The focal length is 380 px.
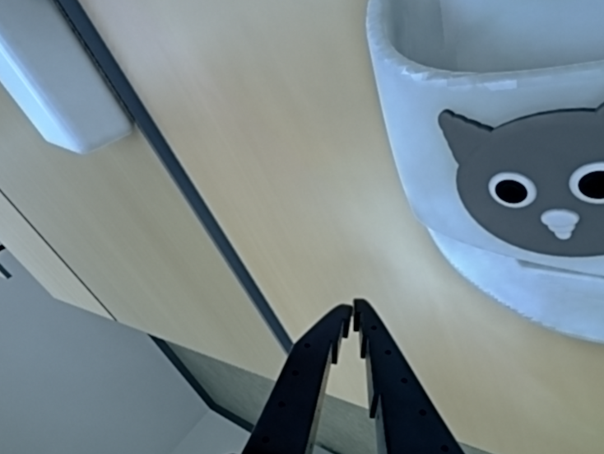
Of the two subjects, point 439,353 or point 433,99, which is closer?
point 433,99

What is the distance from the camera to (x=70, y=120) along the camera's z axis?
9.71 inches

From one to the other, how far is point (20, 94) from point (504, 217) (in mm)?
286

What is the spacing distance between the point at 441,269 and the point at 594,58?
0.108 metres

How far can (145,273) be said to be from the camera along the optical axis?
0.470 metres

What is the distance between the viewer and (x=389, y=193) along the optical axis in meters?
0.177

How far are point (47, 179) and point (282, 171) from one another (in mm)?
395

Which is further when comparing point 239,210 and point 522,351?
point 239,210

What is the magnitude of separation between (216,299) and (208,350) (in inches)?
6.60

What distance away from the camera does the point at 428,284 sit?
194mm

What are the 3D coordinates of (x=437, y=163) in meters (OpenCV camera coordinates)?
(0.035, -0.016, 0.095)

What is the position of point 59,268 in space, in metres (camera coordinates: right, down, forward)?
(-0.498, 0.090, 0.814)

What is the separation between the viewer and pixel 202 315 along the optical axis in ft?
1.426

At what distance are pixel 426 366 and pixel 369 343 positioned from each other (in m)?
0.148

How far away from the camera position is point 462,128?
0.079m

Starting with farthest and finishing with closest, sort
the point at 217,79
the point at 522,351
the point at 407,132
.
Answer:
the point at 217,79, the point at 522,351, the point at 407,132

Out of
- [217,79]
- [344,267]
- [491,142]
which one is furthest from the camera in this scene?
[344,267]

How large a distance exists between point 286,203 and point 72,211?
38.6 centimetres

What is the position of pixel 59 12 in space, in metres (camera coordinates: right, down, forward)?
(-0.143, -0.125, 0.248)

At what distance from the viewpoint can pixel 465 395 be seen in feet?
0.745

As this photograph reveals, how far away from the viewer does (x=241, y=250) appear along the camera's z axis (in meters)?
0.300

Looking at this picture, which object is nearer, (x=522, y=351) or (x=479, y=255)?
(x=479, y=255)

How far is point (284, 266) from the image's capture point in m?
0.274
